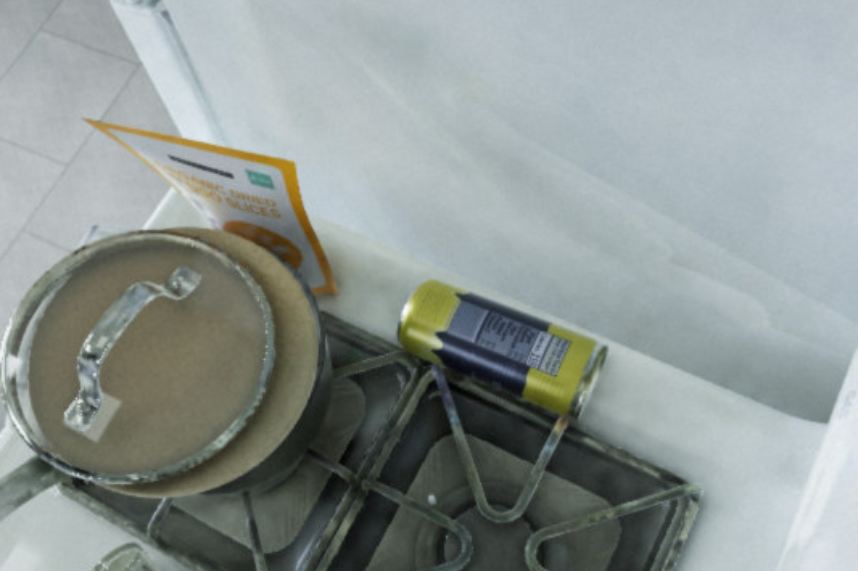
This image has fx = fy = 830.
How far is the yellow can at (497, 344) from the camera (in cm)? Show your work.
Real span ≈ 14.4 cm
Edge pixels: (403, 307), (595, 384)
Span in pixels = √((595 − 403)² + (384 − 307)²) = 207 px
Distance = focal length × real span ÷ span in pixels = 830 × 14.4 ÷ 207 = 57.7 cm
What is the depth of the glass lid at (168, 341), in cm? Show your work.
Real span ≈ 16.7 cm
Edge pixels: (11, 420), (263, 294)
Span in pixels = √((263 − 11)² + (420 − 294)²) = 282 px
Distance = focal length × real span ÷ span in pixels = 830 × 16.7 ÷ 282 = 49.2 cm
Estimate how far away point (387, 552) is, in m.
0.610
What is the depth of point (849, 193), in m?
0.463
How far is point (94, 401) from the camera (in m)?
0.486
